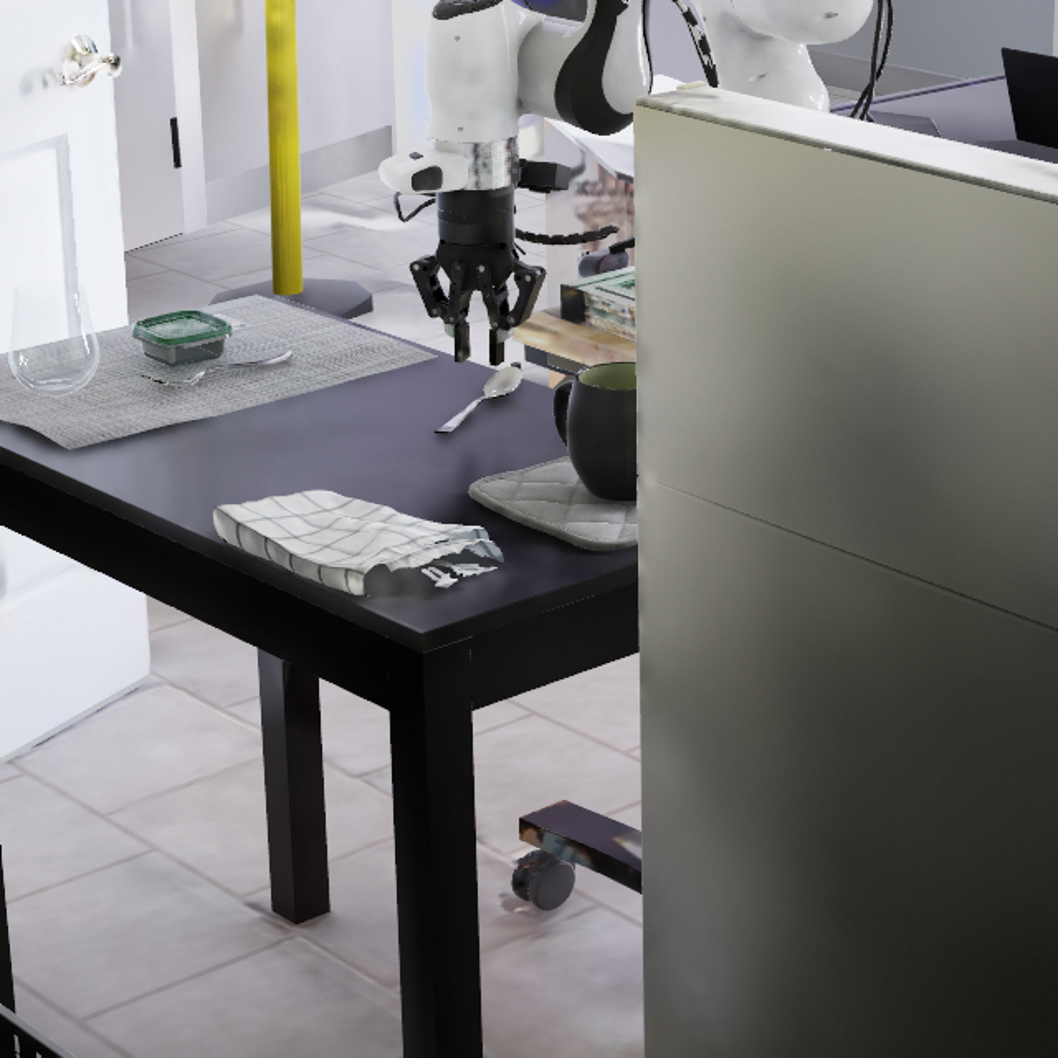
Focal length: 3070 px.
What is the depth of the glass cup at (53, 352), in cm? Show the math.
Actual span ≈ 12.2 cm
Opposite edges: (53, 279), (53, 396)
Span in the image = 396 − 279 = 117 px
Distance from the camera = focal length × actual span ÷ span in the image = 3070 × 12.2 ÷ 117 = 320.1 cm
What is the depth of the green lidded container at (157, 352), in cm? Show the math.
Actual span ≈ 8.6 cm
Opposite edges: (142, 349), (224, 349)
Span in the image = 224 − 142 = 82 px
Distance from the camera = focal length × actual span ÷ span in the image = 3070 × 8.6 ÷ 82 = 322.0 cm
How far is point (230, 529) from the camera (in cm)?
266.5
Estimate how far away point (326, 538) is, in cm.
265.2
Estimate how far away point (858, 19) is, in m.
3.026
